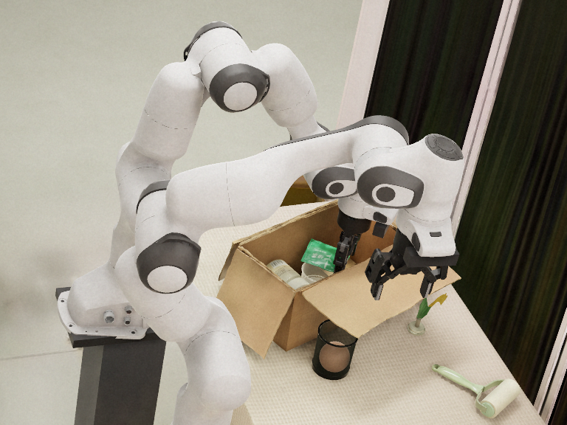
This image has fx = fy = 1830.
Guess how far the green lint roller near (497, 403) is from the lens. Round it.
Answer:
Around 13 feet
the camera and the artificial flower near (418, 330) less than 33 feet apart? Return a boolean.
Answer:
True
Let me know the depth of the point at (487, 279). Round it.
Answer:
Around 15 feet
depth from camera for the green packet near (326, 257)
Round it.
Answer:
Around 13 feet
